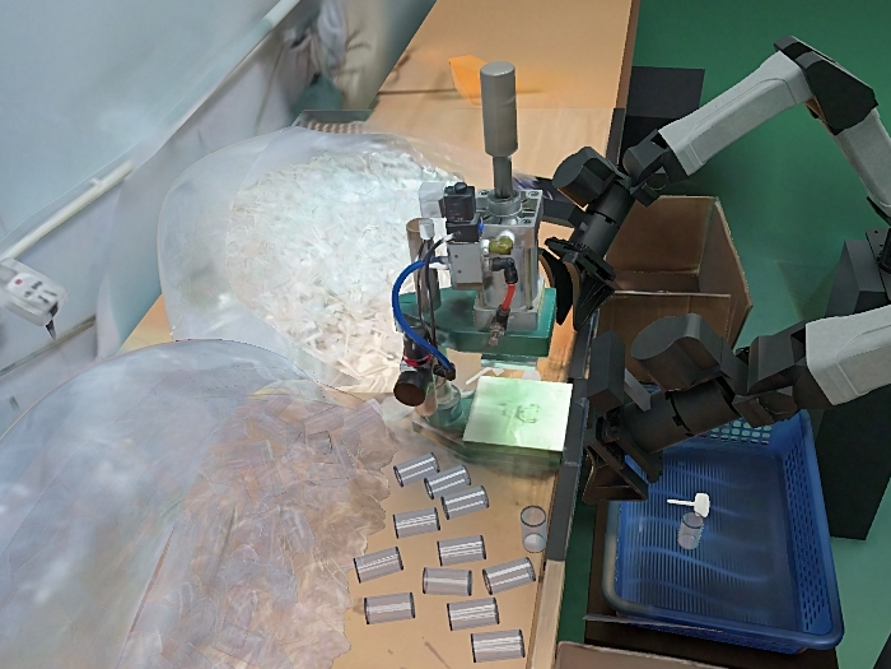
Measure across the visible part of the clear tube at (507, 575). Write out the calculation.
True span ≈ 6.2 cm
Edge pixels: (484, 582), (533, 568)
Span in pixels = √((533 - 484)² + (582 - 568)²) = 51 px
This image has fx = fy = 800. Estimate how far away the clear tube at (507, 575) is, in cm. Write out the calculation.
Depth = focal length × true span / span in pixels = 800 × 6.2 / 51 = 97.3 cm
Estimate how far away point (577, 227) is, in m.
1.085
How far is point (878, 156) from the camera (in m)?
1.123
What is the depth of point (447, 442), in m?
1.107
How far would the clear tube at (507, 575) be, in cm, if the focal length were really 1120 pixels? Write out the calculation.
Depth = focal length × true span / span in pixels = 1120 × 6.2 / 51 = 136.2 cm
